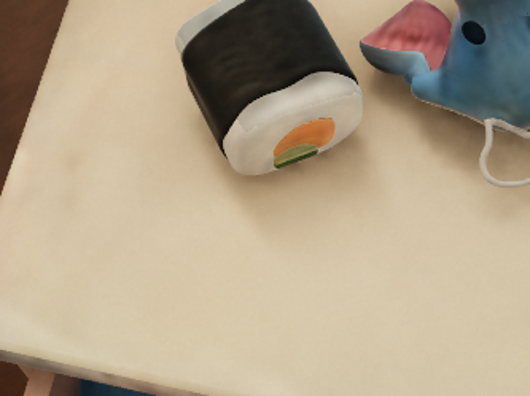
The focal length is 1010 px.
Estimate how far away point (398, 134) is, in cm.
23.6
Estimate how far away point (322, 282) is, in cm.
22.4
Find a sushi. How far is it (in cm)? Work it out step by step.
Location: (263, 53)
Opposite edges: (200, 110), (335, 43)
Apparent size = √((335 - 200)² + (110 - 43)²) = 151 px
Real size ≈ 3.3 cm
Distance from the camera = focal length × real size / apparent size = 1010 × 3.3 / 151 = 22.1 cm
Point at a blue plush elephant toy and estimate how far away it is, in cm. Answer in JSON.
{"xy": [514, 46], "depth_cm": 20.9}
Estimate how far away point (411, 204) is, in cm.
22.9
